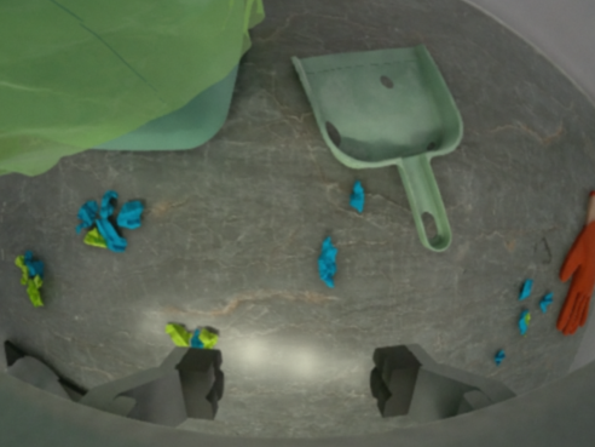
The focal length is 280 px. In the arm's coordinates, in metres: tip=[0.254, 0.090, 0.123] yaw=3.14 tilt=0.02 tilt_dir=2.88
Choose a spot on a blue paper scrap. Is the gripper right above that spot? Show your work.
Blue paper scrap: pixel (330, 269)
Where the gripper would land: (286, 267)
Gap right in the image ≈ 0.038 m
Gap up in the image ≈ 0.000 m
Image right, in the arm's axes = (cos(yaw), sin(yaw)) = (cos(3.14), sin(3.14)) = (-1.000, 0.002)
Image up, in the arm's axes = (-sin(yaw), cos(yaw)) = (-0.002, -1.000)
Move = gap right × image right + gap up × image up = 0.038 × (-1.000, 0.002) + 0.000 × (-0.002, -1.000) = (-0.038, 0.000) m
New position = tip + move = (0.254, 0.090) + (-0.038, 0.000) = (0.216, 0.090) m
Length of the move = √((-0.038)² + 0.000²) = 0.038 m
Lined up (within 0.02 m)? 0.038 ≥ 0.02, so no
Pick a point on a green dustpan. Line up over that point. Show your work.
Green dustpan: pixel (417, 93)
Where the gripper would land: (286, 267)
Gap right in the image ≈ 0.134 m
Gap up in the image ≈ 0.170 m
Image right, in the arm's axes = (cos(yaw), sin(yaw)) = (cos(3.14), sin(3.14)) = (-1.000, 0.002)
Image up, in the arm's axes = (-sin(yaw), cos(yaw)) = (-0.002, -1.000)
Move = gap right × image right + gap up × image up = 0.134 × (-1.000, 0.002) + 0.170 × (-0.002, -1.000) = (-0.134, -0.170) m
New position = tip + move = (0.254, 0.090) + (-0.134, -0.170) = (0.120, -0.080) m
Length of the move = √((-0.134)² + (-0.170)²) = 0.216 m
Lined up already (within 0.02 m)? 0.216 ≥ 0.02, so no
